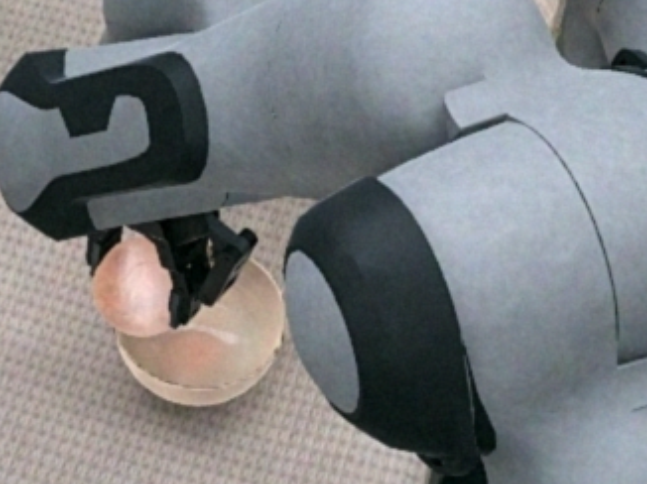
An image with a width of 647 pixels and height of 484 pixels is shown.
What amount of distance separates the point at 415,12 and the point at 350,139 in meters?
0.065

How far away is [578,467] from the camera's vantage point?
1.032 metres

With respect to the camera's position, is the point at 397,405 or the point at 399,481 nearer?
the point at 397,405

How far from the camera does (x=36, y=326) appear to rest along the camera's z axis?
5.893 feet

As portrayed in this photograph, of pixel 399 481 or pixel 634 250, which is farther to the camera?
pixel 399 481

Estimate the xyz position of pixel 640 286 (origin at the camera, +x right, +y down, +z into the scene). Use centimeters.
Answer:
(12.2, 1.7, 102.4)

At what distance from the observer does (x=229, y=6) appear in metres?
1.394

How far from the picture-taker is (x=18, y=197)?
1377mm

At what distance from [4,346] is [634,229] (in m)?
0.837

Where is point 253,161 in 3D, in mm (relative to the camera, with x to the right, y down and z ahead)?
(-32, -36, 1198)

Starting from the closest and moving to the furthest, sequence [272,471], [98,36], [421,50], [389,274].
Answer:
[389,274] < [421,50] < [272,471] < [98,36]

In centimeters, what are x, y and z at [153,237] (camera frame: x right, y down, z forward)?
(-10.2, -0.3, 160.4)

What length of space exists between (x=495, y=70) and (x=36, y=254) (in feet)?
2.636

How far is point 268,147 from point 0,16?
2.634 feet

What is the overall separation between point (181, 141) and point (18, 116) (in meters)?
0.176

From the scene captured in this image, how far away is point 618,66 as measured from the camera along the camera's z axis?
1.110 metres

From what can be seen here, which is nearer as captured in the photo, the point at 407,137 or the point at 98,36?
the point at 407,137

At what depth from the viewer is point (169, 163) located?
1.222 meters

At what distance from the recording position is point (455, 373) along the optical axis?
3.302 ft

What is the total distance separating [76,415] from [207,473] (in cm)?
9.6

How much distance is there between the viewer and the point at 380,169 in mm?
1111

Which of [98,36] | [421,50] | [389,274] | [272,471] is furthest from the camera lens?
[98,36]

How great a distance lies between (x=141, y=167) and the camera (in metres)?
1.245
